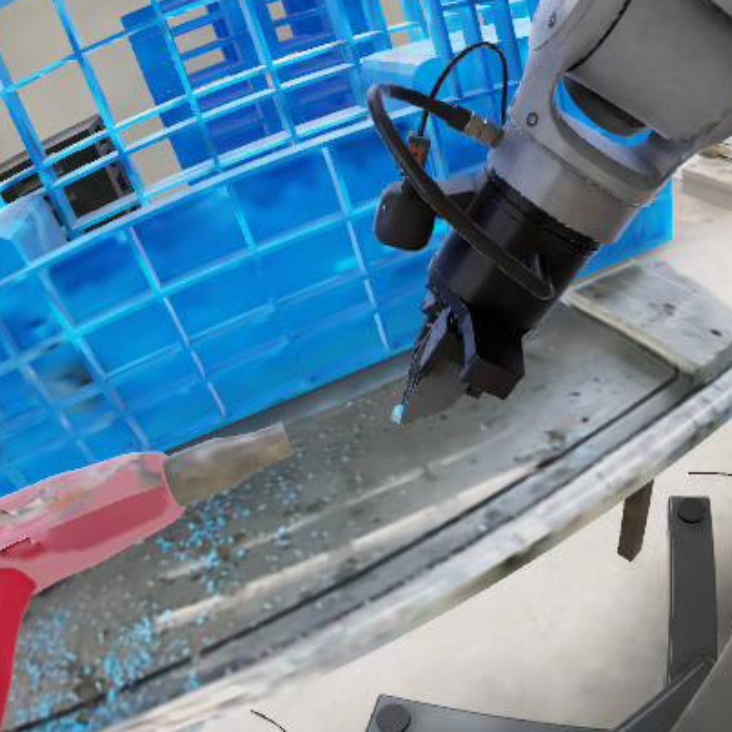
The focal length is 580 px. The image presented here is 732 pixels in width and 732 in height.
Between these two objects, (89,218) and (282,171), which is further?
(89,218)

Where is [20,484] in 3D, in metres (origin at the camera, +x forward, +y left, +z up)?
(0.387, 0.265, -0.090)

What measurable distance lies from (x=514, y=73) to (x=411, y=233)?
173 mm

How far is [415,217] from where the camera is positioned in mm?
270

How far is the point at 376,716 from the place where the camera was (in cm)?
83.6

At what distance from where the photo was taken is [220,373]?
0.394 m

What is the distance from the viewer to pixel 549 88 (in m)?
0.219

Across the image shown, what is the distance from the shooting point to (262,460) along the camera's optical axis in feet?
1.194

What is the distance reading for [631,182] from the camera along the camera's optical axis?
22.5 cm

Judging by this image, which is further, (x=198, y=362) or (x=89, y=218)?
(x=89, y=218)

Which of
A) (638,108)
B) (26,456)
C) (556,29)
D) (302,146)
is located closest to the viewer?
(556,29)

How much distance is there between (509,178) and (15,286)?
30.1cm

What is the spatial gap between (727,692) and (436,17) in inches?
23.18

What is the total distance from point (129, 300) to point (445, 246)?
0.676 feet

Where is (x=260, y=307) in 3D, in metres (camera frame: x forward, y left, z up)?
(0.393, 0.072, 0.040)

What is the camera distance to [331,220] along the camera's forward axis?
0.367 meters

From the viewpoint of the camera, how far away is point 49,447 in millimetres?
378
